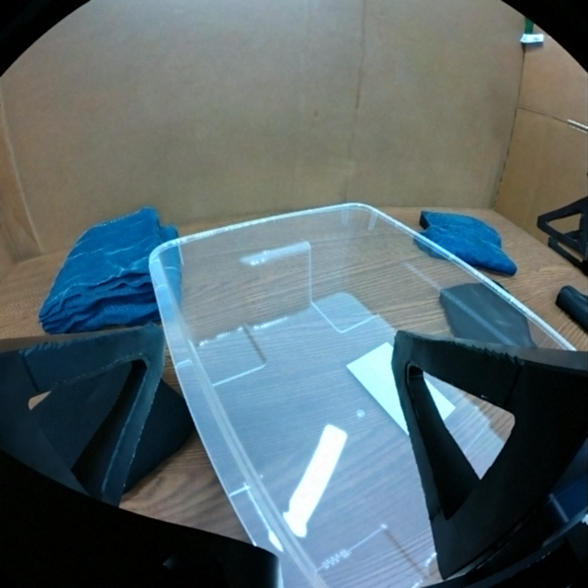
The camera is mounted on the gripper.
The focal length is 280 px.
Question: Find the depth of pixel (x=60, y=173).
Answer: 40.8 cm

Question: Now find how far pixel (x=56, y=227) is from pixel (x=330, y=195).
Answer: 68.4 cm

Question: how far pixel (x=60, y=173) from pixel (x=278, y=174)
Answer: 50.5 cm

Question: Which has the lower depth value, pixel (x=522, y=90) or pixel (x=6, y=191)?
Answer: pixel (x=6, y=191)

